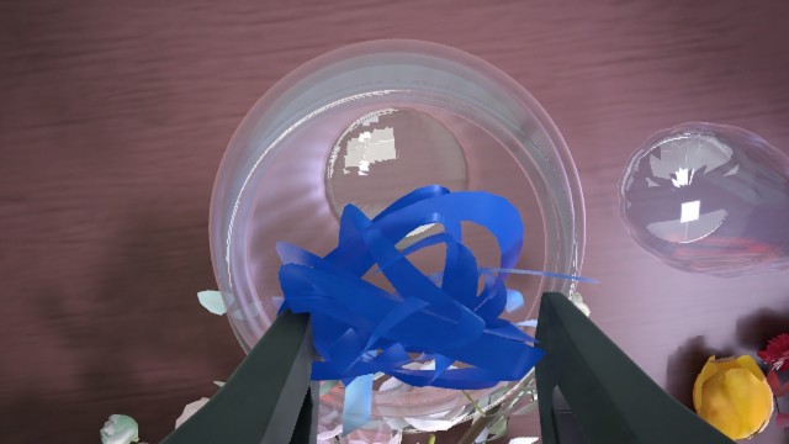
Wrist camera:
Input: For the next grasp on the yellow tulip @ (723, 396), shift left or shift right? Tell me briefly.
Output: The yellow tulip @ (723, 396) lies to the gripper's right.
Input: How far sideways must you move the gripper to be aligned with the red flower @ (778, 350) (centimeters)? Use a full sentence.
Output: For the fingers to line up with the red flower @ (778, 350), the hand should shift 18.1 centimetres to the right.
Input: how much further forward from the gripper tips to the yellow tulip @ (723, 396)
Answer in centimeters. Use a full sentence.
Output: Along the tool axis, the yellow tulip @ (723, 396) sits beyond the tool tip by 14.2 centimetres.
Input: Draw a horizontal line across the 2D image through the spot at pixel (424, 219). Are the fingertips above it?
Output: No.
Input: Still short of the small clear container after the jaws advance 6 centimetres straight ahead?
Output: Yes
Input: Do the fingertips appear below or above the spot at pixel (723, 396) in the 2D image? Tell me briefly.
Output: The fingertips appear above the spot at pixel (723, 396) in the 2D image.
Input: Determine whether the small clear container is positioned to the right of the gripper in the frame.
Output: Yes
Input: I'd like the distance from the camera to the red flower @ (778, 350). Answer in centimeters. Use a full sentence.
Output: The camera's distance to the red flower @ (778, 350) comes out to 36.0 centimetres.
